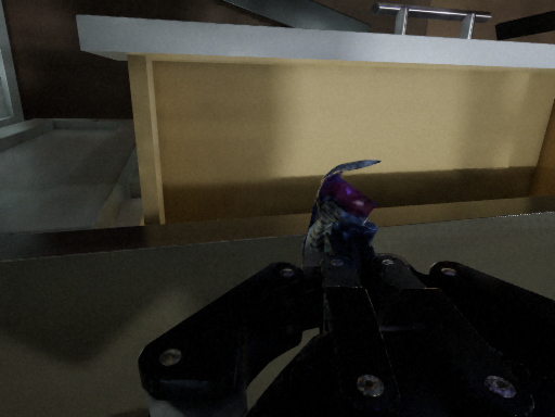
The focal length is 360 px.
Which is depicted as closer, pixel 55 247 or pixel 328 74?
pixel 55 247

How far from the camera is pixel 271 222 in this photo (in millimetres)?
269

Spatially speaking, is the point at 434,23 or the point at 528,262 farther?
the point at 434,23

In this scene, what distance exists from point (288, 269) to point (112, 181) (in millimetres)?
304

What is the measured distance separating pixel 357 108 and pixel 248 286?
35.5cm

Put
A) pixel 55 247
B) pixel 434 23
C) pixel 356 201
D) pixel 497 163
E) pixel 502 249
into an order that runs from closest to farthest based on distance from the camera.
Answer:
1. pixel 356 201
2. pixel 55 247
3. pixel 502 249
4. pixel 497 163
5. pixel 434 23

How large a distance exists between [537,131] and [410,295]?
541 mm

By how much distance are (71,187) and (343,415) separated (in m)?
0.350

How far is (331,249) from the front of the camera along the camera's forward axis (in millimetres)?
141

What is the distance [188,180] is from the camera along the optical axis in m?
0.393

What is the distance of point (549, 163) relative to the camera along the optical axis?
0.509 meters

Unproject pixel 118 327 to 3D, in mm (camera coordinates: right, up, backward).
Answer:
(-104, -78, -234)

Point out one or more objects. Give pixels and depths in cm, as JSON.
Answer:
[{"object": "snack pack", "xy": [333, 204], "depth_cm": 14.9}]

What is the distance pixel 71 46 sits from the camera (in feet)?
3.061

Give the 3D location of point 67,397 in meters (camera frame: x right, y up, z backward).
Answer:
(-0.141, -0.127, -0.240)

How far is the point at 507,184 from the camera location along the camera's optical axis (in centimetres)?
52.3

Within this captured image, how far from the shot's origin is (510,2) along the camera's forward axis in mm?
1236

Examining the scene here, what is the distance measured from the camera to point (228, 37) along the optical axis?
0.755ft
